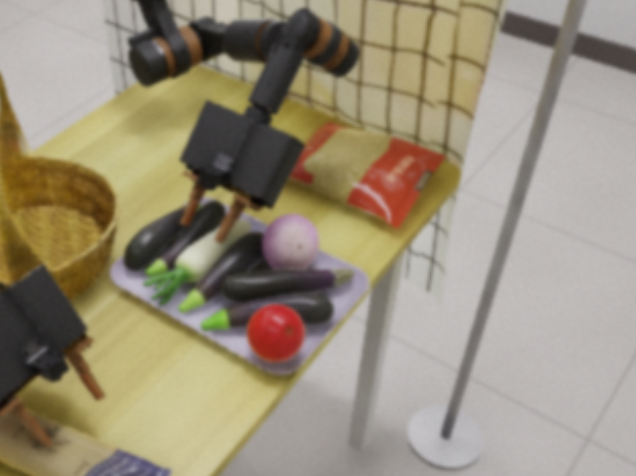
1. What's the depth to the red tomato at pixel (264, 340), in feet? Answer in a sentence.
The red tomato at pixel (264, 340) sits about 3.1 feet away.
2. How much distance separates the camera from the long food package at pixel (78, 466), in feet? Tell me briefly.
Approximately 2.7 feet.
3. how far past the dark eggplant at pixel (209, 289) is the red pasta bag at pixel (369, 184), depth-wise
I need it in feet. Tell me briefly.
Estimated 0.5 feet.
